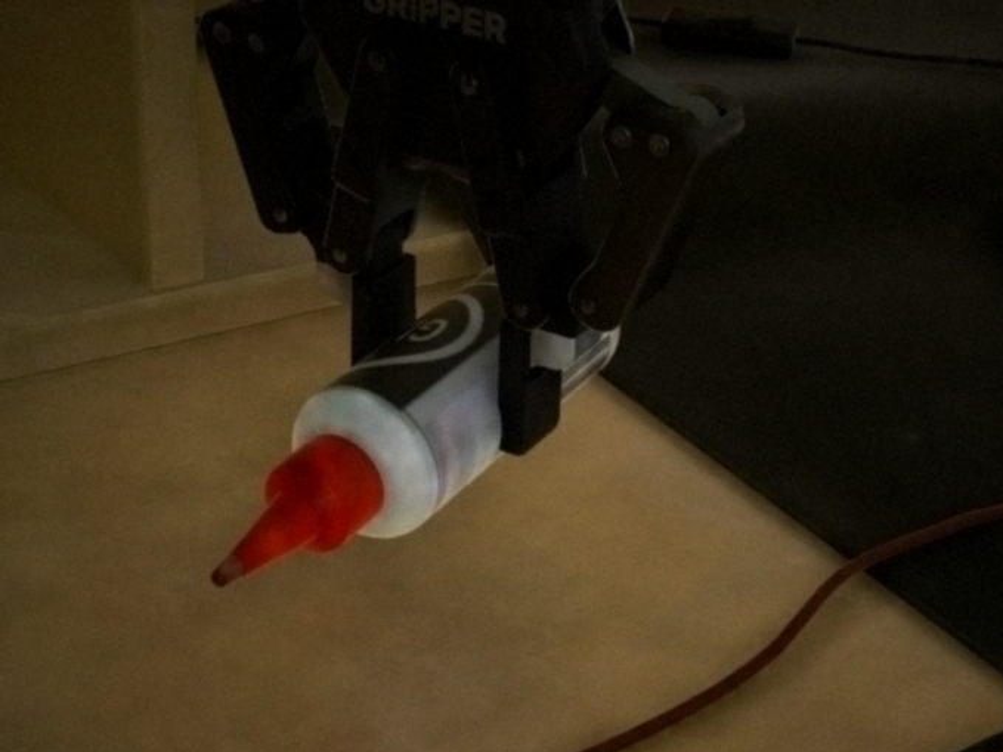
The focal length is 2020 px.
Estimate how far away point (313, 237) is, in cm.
51.6
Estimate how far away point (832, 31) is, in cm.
90.7
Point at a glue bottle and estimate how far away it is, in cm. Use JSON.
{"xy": [409, 380], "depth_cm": 49.0}
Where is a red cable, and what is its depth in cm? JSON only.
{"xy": [737, 677], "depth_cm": 48.5}
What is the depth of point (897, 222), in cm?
74.6
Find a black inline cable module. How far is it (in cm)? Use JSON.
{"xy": [736, 24], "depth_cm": 86.1}
